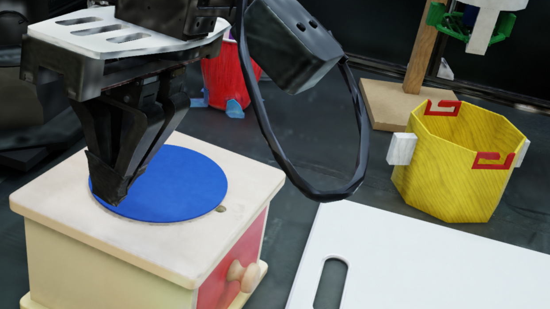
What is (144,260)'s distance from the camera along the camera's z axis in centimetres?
37.7

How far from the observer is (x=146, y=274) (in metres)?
0.396

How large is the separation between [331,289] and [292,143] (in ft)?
0.839

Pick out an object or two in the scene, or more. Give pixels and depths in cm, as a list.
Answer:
- yellow octagonal container (426, 160): 64.0 cm

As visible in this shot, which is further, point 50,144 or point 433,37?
point 433,37

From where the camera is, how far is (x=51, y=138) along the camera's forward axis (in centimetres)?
62.9

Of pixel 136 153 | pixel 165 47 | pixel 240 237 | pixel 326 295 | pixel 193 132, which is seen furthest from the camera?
pixel 193 132

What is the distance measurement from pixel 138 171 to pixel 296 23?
0.146 m

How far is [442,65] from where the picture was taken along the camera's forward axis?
37.76 inches

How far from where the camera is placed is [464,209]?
64.8 centimetres

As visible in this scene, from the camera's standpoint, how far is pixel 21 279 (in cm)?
49.2

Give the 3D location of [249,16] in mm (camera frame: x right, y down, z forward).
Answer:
(-12, -67, 289)

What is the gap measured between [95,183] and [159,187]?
0.242 ft

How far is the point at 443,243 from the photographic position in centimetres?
61.3

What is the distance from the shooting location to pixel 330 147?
758 mm

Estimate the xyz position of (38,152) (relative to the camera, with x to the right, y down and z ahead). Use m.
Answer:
(-0.241, -0.002, 0.610)

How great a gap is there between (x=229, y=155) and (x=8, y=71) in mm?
266

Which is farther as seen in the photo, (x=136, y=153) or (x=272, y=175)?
(x=272, y=175)
